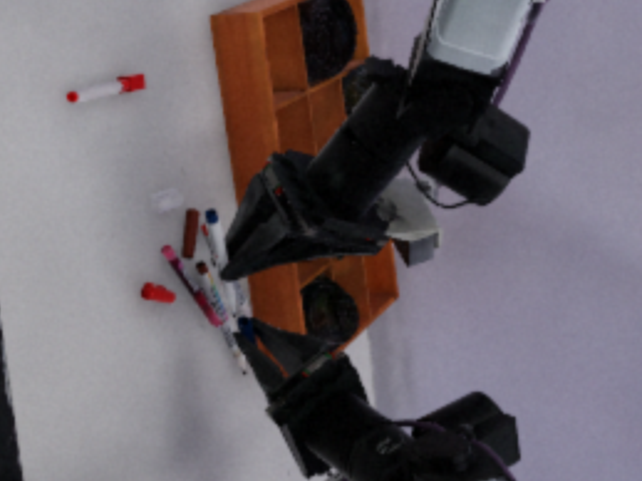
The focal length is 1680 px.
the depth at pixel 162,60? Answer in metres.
About 1.42m.
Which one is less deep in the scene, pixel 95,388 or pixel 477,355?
Closer: pixel 95,388
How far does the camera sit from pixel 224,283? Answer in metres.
1.32m from the camera.
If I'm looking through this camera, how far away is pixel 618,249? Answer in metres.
Pixel 618,249 sits about 1.77m away.
